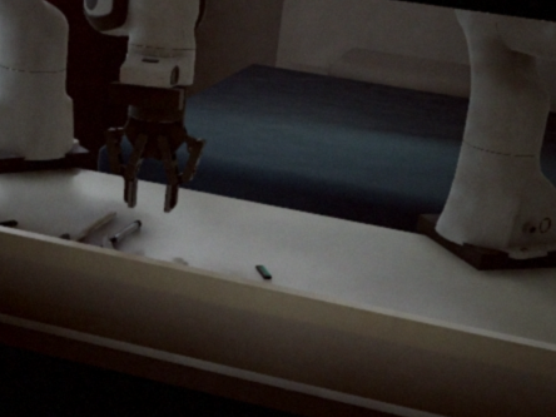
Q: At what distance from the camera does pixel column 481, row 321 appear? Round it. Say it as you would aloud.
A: One hundred thirty centimetres.
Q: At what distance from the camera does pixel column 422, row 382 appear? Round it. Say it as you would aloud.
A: One hundred five centimetres.
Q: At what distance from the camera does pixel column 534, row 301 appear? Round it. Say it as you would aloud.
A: One hundred forty centimetres.
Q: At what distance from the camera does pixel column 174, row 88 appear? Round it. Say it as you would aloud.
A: One hundred thirty centimetres.
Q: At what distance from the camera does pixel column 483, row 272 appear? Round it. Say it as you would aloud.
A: One hundred forty-eight centimetres.
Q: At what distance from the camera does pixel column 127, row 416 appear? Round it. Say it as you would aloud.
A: One hundred fourteen centimetres.
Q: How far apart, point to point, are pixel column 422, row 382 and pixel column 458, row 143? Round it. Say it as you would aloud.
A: Two hundred thirteen centimetres.
